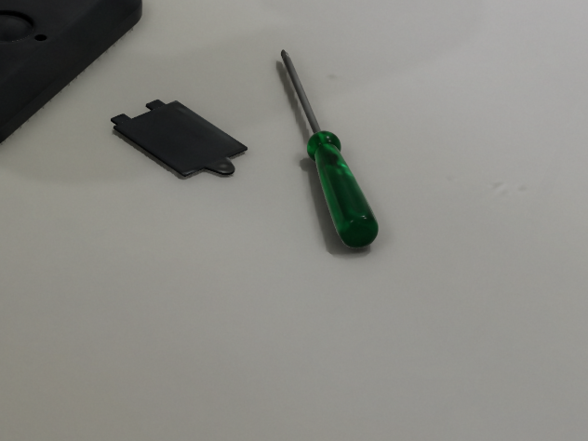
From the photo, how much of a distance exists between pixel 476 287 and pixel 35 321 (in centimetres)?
22.5

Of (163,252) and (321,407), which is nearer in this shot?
(321,407)

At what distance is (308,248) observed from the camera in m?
1.555

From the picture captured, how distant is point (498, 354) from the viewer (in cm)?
148.7

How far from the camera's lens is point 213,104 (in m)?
1.666

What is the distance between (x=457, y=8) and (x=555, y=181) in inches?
7.35

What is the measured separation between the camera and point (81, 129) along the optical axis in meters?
1.638

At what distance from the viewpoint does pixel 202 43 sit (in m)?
1.720

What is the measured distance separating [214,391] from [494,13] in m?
0.406

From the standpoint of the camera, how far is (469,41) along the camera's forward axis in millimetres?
1737

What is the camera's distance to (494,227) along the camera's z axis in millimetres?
1580

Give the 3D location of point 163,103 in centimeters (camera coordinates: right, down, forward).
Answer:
(-7.2, -6.4, 166.2)

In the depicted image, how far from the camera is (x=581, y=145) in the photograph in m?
1.650

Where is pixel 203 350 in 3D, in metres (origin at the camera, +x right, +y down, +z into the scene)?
(-0.044, 0.063, 1.478)

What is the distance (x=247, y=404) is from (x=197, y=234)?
14.4 cm
